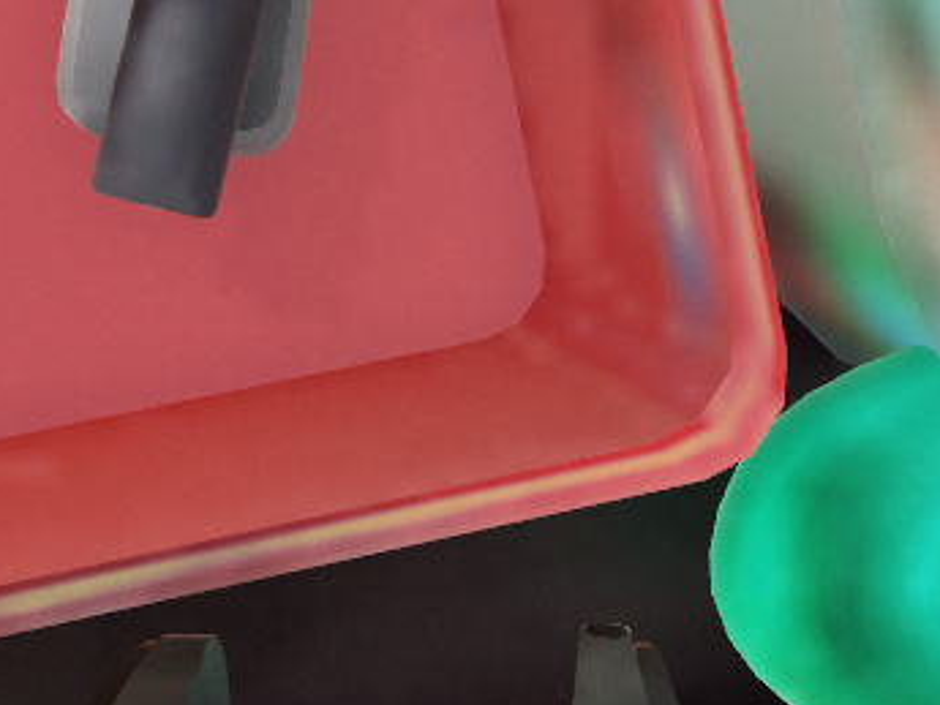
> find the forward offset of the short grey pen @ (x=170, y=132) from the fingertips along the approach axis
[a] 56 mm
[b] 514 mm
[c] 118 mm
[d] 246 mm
[a]
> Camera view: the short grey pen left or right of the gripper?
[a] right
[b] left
[b]
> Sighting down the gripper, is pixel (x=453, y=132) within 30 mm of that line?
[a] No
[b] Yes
[b]
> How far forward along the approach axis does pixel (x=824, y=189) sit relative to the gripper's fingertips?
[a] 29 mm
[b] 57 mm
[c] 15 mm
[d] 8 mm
[b]
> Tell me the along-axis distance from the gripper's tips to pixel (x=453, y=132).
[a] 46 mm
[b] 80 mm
[b]
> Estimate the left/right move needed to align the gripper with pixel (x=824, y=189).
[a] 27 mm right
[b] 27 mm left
[a]
